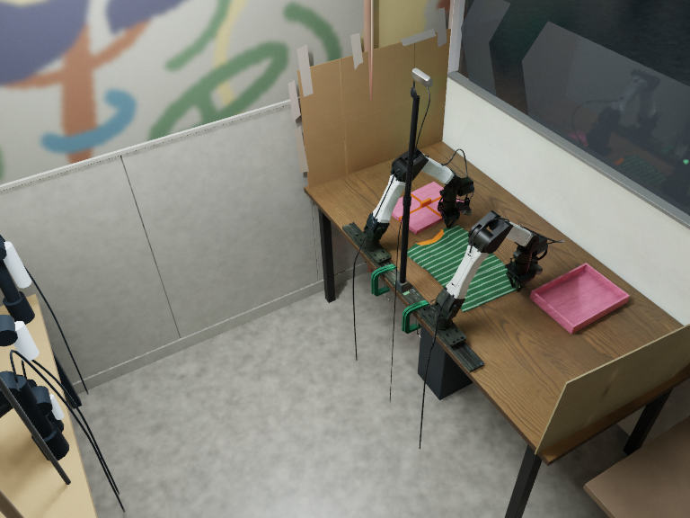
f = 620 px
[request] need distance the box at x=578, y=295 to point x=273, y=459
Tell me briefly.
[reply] Straight-line distance, the box at x=578, y=295 to point x=273, y=459: 1.5 metres.
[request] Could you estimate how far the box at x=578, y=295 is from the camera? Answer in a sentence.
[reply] The camera's distance to the box at x=578, y=295 comes out to 2.4 metres.
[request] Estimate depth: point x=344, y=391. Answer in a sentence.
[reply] The image puts point x=344, y=391 at a depth of 3.0 metres.
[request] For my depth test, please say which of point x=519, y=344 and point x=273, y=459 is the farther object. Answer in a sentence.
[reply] Measured from the camera, the farther of point x=519, y=344 and point x=273, y=459 is point x=273, y=459.
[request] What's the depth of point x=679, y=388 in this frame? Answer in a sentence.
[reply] The image puts point x=679, y=388 at a depth of 2.4 metres.
